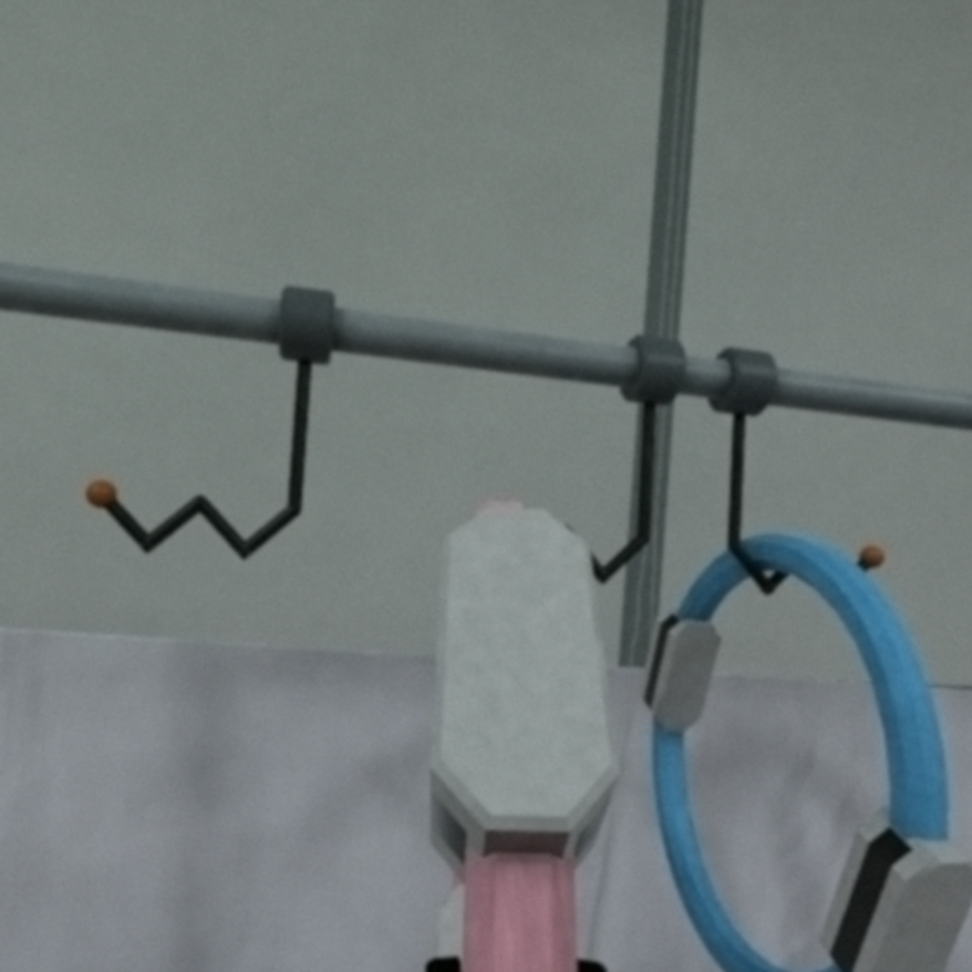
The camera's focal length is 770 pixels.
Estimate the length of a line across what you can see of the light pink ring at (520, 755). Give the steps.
Physical span: about 3.7 cm
Edges: (430, 836), (597, 836)
Span in the image = 597 - 430 = 167 px
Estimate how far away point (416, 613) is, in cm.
88.8
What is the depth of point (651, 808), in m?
0.70
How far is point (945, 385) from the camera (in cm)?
104.5
